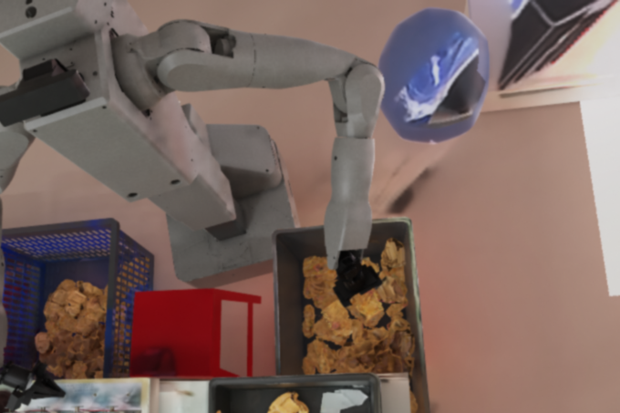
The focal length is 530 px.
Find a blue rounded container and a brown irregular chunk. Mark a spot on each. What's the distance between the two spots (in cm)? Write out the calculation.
Blue rounded container: at (424, 96), depth ~ 192.1 cm
Brown irregular chunk: at (358, 348), depth ~ 154.3 cm
Difference in the image plane ~ 90.2 cm
Depth difference = 192.1 - 154.3 = 37.8 cm
Total distance = sqrt(difference in the image plane**2 + depth difference**2) = sqrt(90.2**2 + 37.8**2) = 97.8 cm
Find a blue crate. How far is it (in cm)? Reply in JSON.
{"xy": [87, 272], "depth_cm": 243.4}
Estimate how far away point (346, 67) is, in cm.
122.3
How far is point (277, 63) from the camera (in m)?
1.139
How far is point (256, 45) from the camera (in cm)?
112.0
